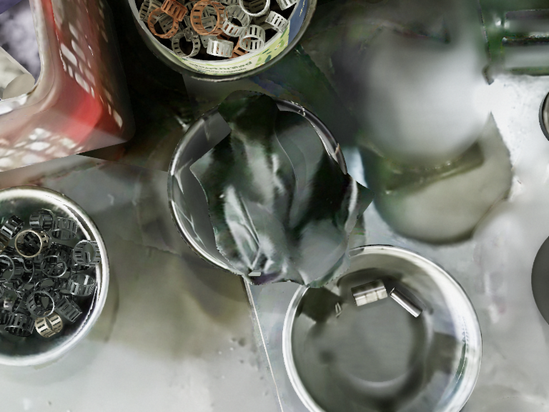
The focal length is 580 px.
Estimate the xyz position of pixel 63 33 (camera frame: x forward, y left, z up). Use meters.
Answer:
(0.527, 0.192, 0.157)

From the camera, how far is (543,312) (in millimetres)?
686

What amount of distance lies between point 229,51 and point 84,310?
385mm

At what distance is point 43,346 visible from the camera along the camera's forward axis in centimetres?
73.3

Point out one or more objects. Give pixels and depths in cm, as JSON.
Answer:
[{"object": "grey rag", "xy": [269, 169], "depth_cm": 65.3}]

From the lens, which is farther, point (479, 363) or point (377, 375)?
point (377, 375)

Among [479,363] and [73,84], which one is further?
[479,363]

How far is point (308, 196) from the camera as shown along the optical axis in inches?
26.08

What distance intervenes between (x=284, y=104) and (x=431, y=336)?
333 millimetres

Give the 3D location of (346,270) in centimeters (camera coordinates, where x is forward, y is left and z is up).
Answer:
(64.2, -7.9, -7.1)

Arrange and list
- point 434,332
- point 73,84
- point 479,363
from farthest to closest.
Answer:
1. point 434,332
2. point 479,363
3. point 73,84

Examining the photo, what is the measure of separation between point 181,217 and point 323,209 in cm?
17.1

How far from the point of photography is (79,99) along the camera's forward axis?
54.4cm

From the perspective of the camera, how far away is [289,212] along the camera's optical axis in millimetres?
667

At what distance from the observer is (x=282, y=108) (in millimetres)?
691

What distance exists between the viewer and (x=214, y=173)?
67.4cm

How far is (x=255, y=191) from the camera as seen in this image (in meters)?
0.673

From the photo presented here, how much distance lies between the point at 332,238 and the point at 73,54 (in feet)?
1.059
